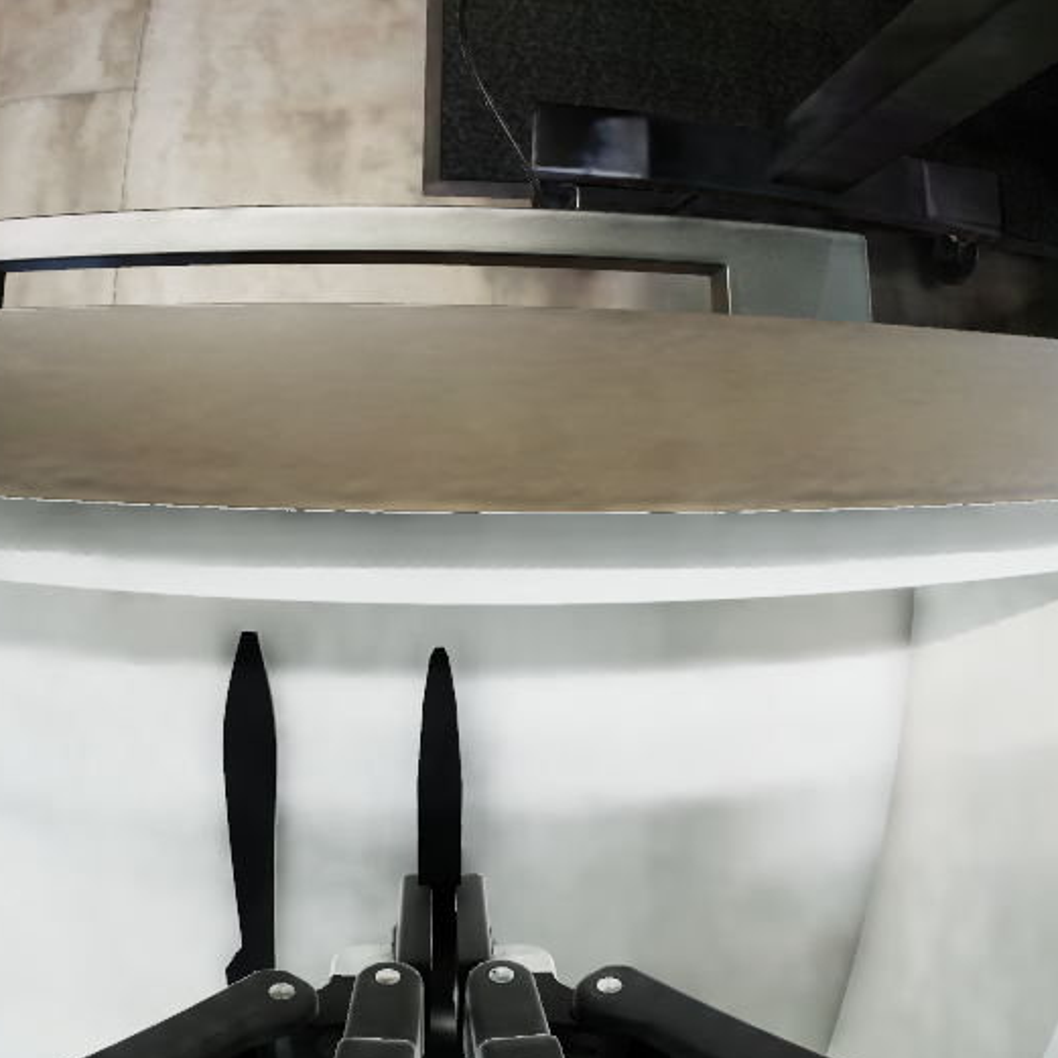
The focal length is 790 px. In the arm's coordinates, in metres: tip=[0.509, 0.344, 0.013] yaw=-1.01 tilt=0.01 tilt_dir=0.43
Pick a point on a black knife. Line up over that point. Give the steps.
Black knife: pixel (254, 906)
Where the gripper would land: (438, 873)
Offset right in the picture ≈ -0.046 m
Offset up in the picture ≈ -0.010 m
Picture right, in the arm's axes = (cos(yaw), sin(yaw)) = (cos(-1.01), sin(-1.01)) = (0.532, -0.847)
Picture up, in the arm's axes = (-sin(yaw), cos(yaw)) = (0.847, 0.532)
Move = offset right × picture right + offset up × picture up = -0.046 × (0.532, -0.847) + (-0.010) × (0.847, 0.532) = (-0.033, 0.034) m
Goal = tip + move = (0.509, 0.344) + (-0.033, 0.034) = (0.476, 0.378) m
Distance to move = √((-0.033)² + 0.034²) = 0.047 m
Lined up already (within 0.02 m)? 0.047 ≥ 0.02, so no
